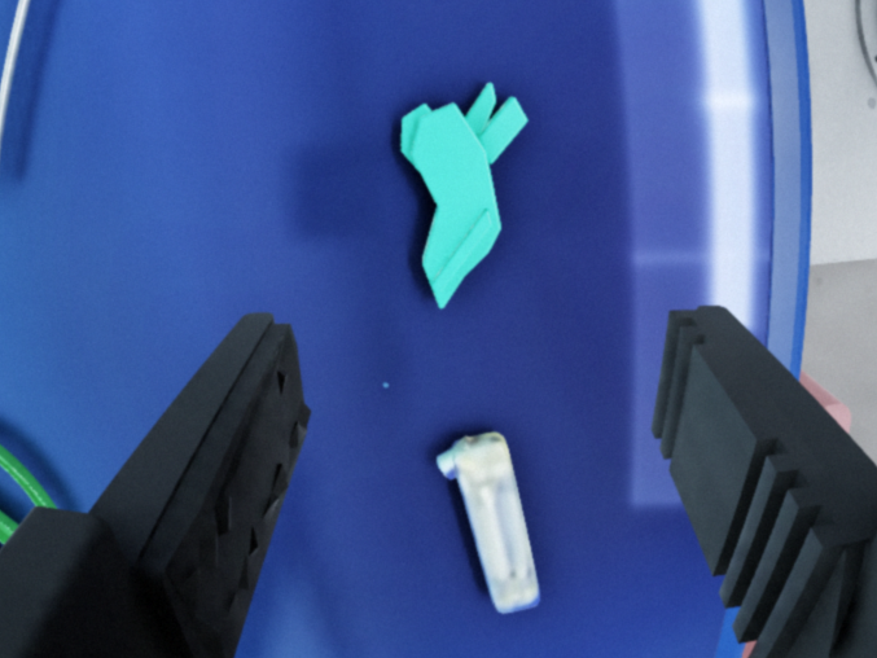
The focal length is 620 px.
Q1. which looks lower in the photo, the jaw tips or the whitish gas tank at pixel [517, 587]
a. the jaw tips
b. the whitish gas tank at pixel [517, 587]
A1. b. the whitish gas tank at pixel [517, 587]

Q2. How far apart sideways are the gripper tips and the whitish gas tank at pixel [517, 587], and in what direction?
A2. 0.6 inches right

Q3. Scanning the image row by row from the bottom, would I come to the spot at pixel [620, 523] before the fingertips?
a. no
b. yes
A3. b. yes

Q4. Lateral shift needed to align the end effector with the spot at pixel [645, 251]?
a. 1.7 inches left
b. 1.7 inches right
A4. b. 1.7 inches right

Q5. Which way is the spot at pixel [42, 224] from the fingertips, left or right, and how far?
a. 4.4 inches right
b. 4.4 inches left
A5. b. 4.4 inches left

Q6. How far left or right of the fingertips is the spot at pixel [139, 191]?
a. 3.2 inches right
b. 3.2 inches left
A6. b. 3.2 inches left

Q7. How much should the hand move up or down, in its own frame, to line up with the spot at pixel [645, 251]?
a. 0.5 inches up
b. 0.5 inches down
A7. b. 0.5 inches down

